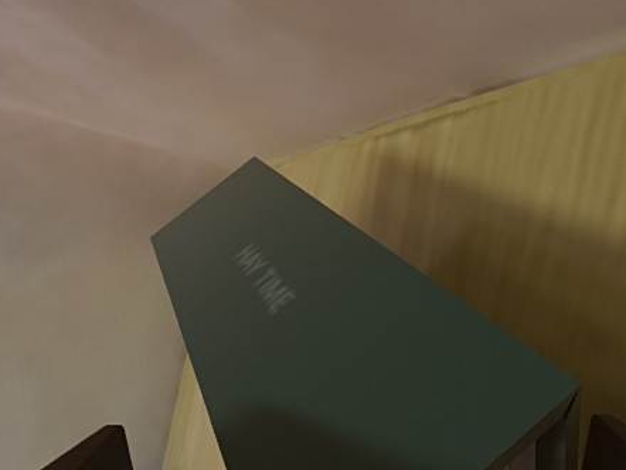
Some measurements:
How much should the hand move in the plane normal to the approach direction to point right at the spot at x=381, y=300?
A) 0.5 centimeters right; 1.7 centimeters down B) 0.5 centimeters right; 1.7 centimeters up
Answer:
B)
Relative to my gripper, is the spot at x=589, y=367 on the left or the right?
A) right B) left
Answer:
A)
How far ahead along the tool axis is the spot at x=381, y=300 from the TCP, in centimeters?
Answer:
1.8 centimeters
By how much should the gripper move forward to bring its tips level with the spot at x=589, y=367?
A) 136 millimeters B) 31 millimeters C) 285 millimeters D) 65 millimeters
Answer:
B)
